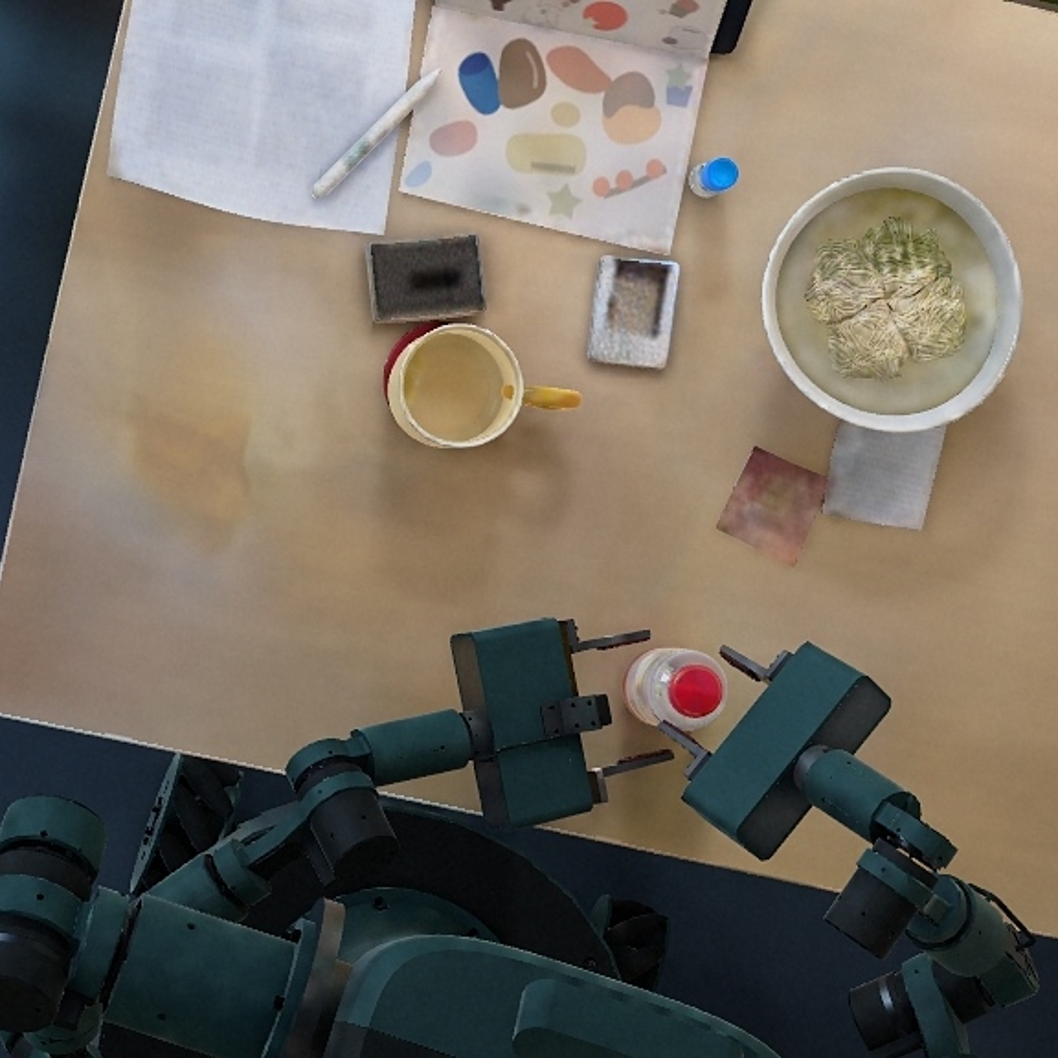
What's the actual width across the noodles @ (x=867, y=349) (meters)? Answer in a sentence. A grasp on the noodles @ (x=867, y=349) requires a jaw opening of about 0.06 m.
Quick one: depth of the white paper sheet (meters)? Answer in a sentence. The image puts the white paper sheet at a depth of 4.45 m.
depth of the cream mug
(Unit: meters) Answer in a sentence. From the viewpoint of this photo, the cream mug is 4.47 m away.
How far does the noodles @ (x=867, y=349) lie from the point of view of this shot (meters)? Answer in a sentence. The camera's distance to the noodles @ (x=867, y=349) comes out to 4.45 m.
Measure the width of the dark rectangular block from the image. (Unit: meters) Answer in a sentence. The dark rectangular block measures 0.09 m across.
